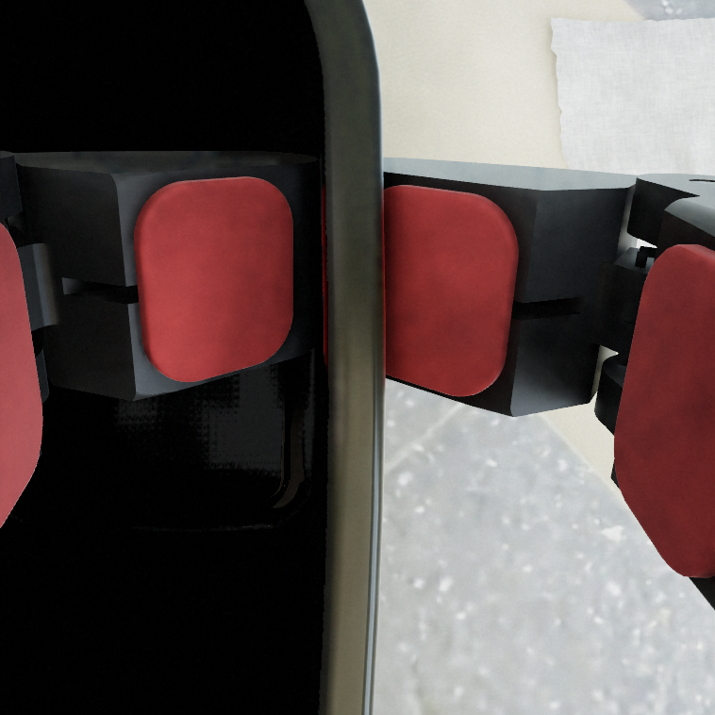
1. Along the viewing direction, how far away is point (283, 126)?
It's 20.9 centimeters away.
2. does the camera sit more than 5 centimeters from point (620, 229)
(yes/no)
Yes
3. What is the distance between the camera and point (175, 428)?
I'd estimate 34.3 centimeters.
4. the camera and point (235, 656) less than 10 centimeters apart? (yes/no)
No
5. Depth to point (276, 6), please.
Looks like 12.6 centimeters.
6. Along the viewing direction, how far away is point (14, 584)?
Close to 28.9 centimeters.
